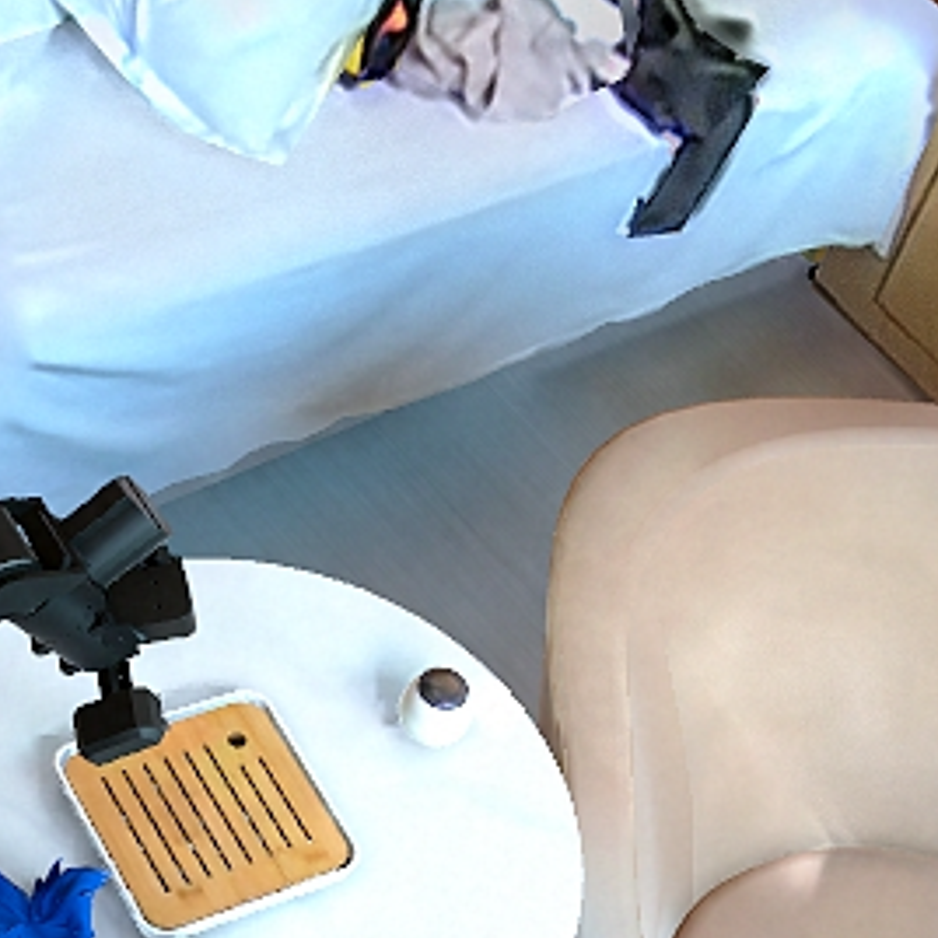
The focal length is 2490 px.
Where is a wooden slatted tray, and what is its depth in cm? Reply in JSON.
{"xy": [180, 743], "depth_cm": 215.8}
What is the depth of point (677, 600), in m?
2.454
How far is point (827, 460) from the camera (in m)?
2.504
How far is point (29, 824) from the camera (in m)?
2.088
